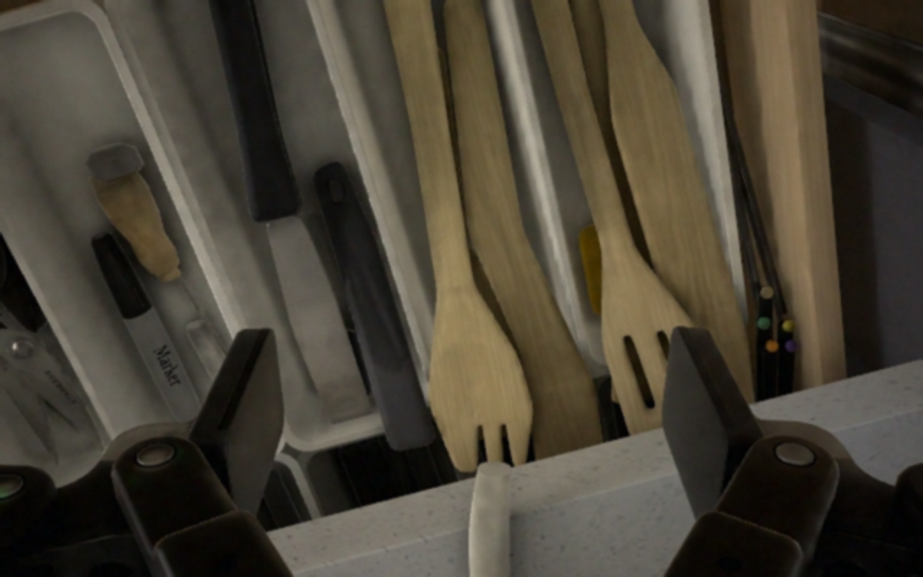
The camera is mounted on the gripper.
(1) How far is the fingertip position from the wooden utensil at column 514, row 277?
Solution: Roughly 0.336 meters.
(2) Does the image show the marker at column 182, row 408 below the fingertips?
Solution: Yes.
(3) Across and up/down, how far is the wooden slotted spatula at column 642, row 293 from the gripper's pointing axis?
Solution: 0.101 meters right, then 0.134 meters down.
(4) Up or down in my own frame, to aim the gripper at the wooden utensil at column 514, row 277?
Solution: Down.
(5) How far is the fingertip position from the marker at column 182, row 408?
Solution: Roughly 0.427 meters.
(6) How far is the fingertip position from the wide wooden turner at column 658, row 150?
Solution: Roughly 0.345 meters.
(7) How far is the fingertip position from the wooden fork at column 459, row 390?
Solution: Roughly 0.349 meters.
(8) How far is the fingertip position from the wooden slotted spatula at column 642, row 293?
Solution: Roughly 0.347 meters.
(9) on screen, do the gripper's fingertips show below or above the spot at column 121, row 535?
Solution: Above.
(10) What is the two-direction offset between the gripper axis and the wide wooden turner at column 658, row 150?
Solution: 0.107 meters right, then 0.057 meters down.
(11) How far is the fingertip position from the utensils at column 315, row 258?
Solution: Roughly 0.339 meters.
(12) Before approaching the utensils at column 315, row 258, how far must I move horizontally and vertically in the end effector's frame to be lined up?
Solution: 0.085 meters left, then 0.115 meters down.
